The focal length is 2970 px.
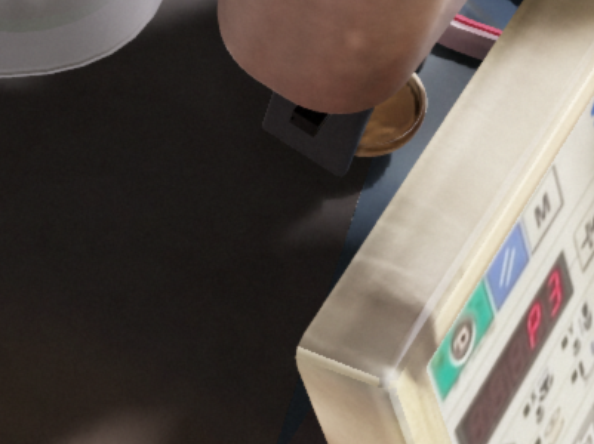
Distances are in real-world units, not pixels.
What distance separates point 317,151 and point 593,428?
0.124 m

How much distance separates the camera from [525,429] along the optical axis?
0.674 meters

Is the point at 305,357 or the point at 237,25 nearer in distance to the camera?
the point at 305,357

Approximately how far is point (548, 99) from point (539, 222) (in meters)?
0.030

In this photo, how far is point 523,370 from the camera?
667 mm

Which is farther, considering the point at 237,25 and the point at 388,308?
the point at 237,25

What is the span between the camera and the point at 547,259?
666 mm

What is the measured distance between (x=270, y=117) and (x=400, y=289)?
0.179 meters

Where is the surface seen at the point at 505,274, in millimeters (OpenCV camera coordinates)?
(46, 11, 649)

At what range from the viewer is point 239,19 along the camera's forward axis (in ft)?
2.205

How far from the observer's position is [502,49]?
0.662 meters

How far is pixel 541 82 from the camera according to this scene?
2.127ft

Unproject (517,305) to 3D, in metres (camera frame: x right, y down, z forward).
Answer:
(0.049, 0.018, 0.657)

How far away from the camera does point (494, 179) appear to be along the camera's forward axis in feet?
2.071

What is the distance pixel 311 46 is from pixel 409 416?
0.095 metres

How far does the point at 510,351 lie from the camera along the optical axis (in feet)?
2.162
